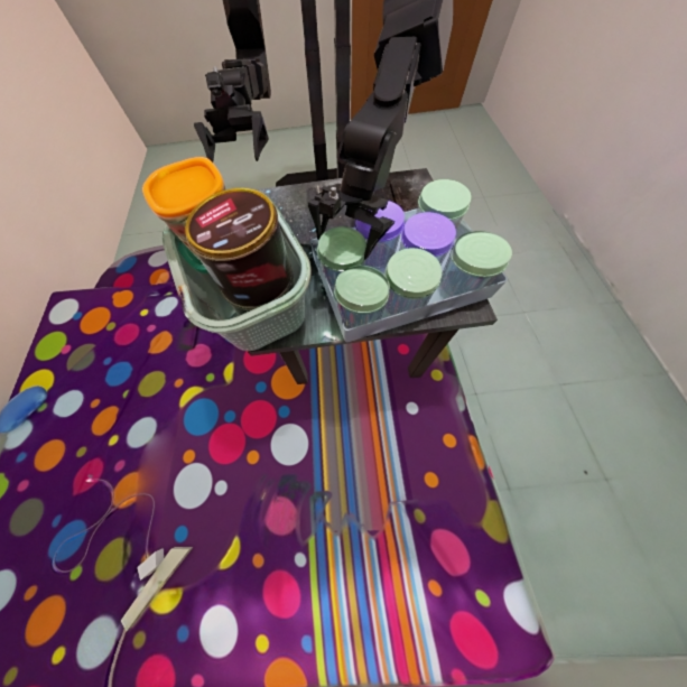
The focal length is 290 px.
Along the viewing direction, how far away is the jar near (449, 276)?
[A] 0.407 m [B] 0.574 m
B
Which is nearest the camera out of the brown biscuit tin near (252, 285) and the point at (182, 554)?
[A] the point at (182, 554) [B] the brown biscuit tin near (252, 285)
B
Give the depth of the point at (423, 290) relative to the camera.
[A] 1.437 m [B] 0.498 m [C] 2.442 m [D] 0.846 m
B
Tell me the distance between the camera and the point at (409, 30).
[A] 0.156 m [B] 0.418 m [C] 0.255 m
B
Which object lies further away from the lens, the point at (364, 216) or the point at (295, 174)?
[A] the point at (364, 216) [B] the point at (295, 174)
B
